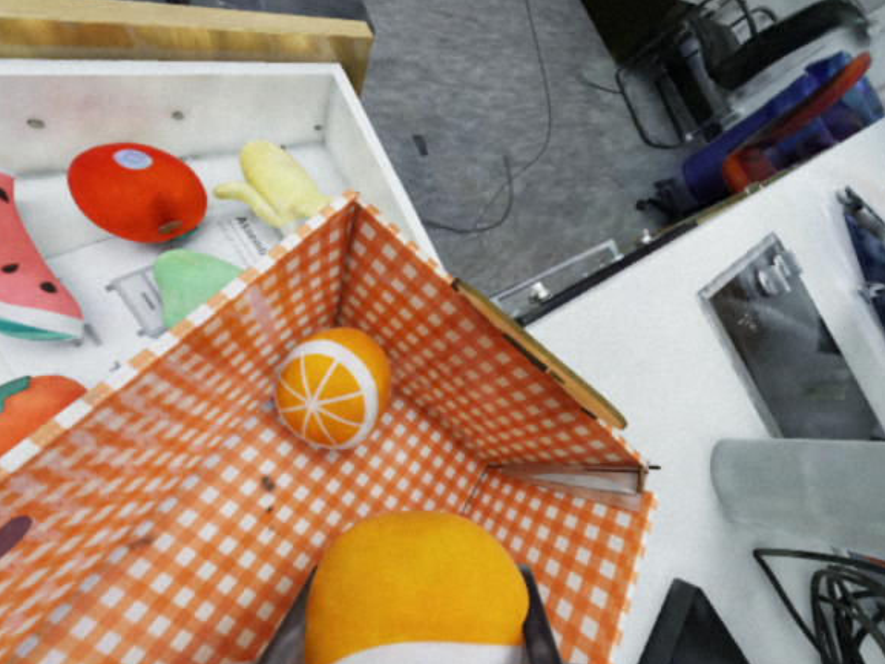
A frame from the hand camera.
To line up with the big red apple plush at (143,178), the gripper must shift left.
Measured against the claw, the grey cylinder at (864,517) lies right.
Looking down the gripper's axis, the fingertips are behind the grey cylinder at (864,517) by 13.4 cm.
